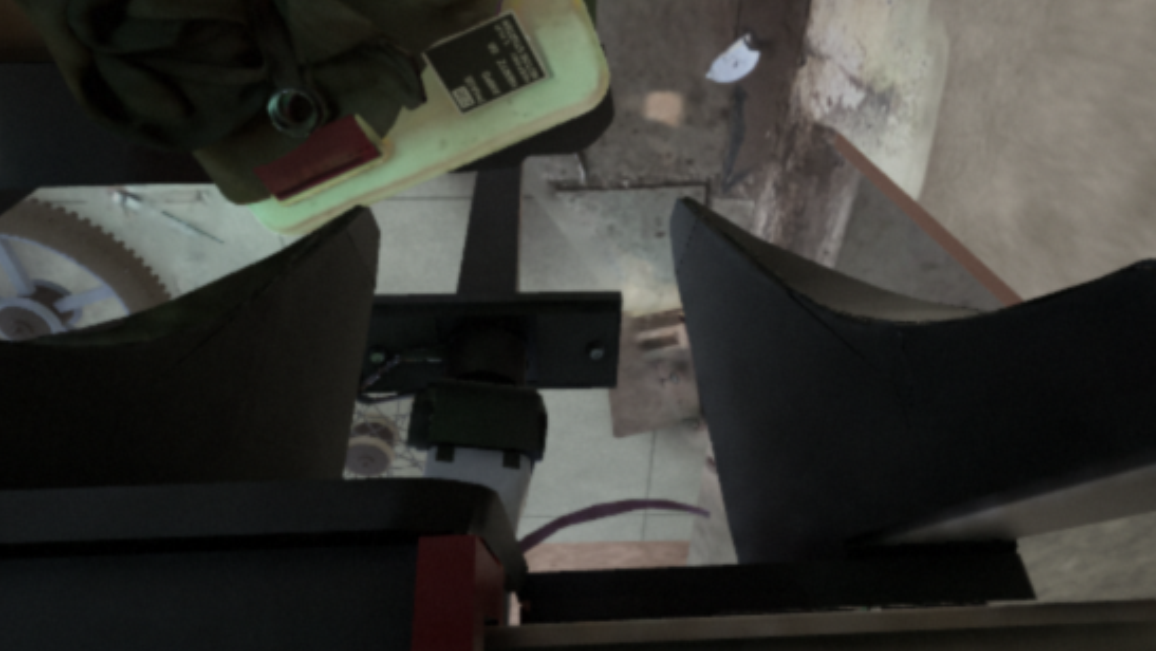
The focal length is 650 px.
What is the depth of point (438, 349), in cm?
51.0
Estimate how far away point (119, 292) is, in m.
1.432
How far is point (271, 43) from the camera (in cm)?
30.0
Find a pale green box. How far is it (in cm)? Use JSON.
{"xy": [527, 56], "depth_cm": 31.6}
